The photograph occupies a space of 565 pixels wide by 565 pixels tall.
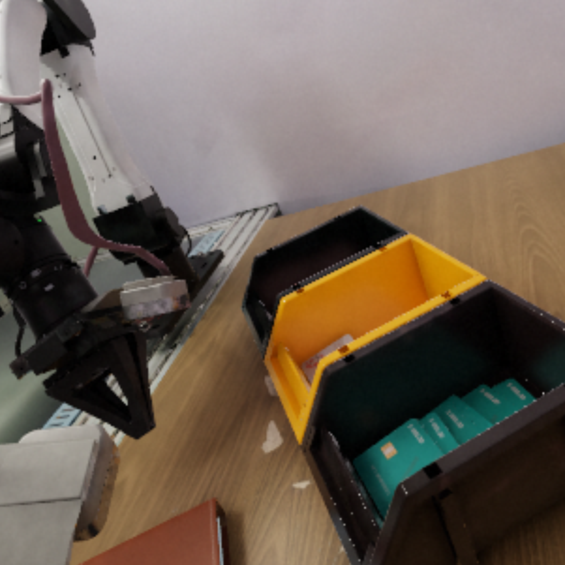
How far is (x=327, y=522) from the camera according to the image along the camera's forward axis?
14.07 inches

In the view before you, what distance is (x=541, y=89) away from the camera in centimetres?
73.1

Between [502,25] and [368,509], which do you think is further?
[502,25]

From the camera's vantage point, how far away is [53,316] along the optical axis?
410 mm

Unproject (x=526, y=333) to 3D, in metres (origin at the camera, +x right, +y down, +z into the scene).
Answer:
(0.169, 0.034, 0.347)

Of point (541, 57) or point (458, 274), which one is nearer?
point (458, 274)

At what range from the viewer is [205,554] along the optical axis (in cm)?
35.0

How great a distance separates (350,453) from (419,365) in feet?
0.268

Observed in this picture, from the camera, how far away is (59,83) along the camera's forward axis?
578 mm

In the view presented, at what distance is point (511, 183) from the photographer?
66.5 centimetres

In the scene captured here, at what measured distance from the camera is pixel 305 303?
46.9cm

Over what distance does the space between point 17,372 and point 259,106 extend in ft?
2.068

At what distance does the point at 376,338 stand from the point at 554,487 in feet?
0.447

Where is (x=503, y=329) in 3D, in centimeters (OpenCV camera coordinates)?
(16.6, 3.4, 37.6)

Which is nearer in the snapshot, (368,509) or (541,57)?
(368,509)

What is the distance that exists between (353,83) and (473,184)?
10.47 inches

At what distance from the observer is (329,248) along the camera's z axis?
58.9 cm
